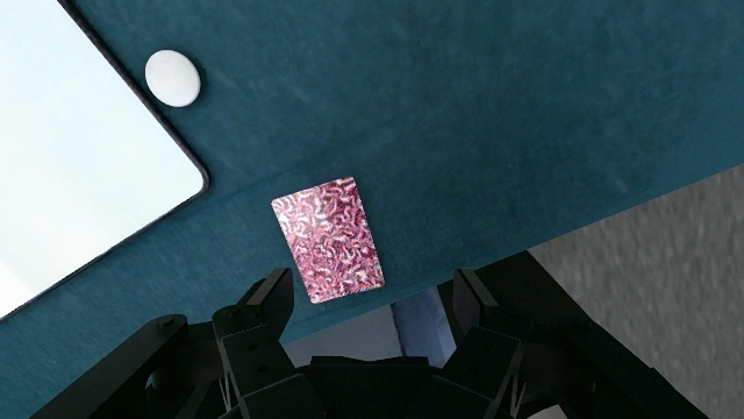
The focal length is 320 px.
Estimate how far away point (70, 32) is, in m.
0.18
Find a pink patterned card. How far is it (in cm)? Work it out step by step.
Position in the image: (341, 256)
Endpoints: (293, 254), (369, 229)
Size in pixels = sqrt((369 - 293)**2 + (254 - 229)**2) = 80 px
True size ~ 5.8 cm
Distance = focal length * true size / size in pixels = 320 * 5.8 / 80 = 23.2 cm
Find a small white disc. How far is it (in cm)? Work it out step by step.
Position in the image: (177, 73)
Endpoints: (155, 95), (190, 60)
Size in pixels = sqrt((190 - 155)**2 + (95 - 60)**2) = 49 px
True size ~ 2.9 cm
Distance = focal length * true size / size in pixels = 320 * 2.9 / 49 = 18.9 cm
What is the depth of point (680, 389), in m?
1.30
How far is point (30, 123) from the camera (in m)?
0.20
